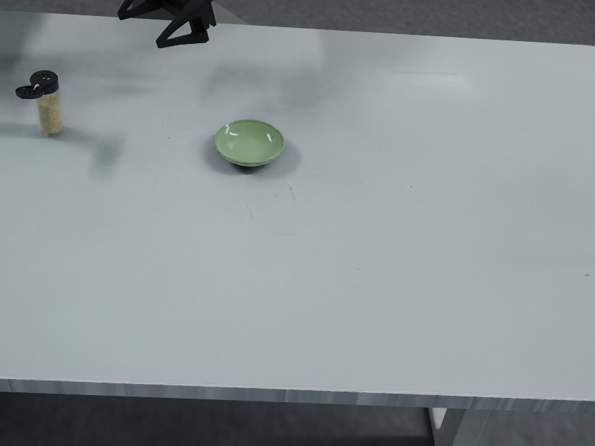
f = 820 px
Pixel <26, 304> vs the seasoning shaker bottle seen at <49, 117>, which is nearer the lens?
pixel <26, 304>
Pixel <231, 101> vs pixel <500, 258>, which is nearer the lens?
pixel <500, 258>
Pixel <251, 298> vs pixel <176, 163>, which is nearer the lens?
pixel <251, 298>
Pixel <13, 265> vs the light green dish seen at <264, 144>, which is nearer the lens?
pixel <13, 265>
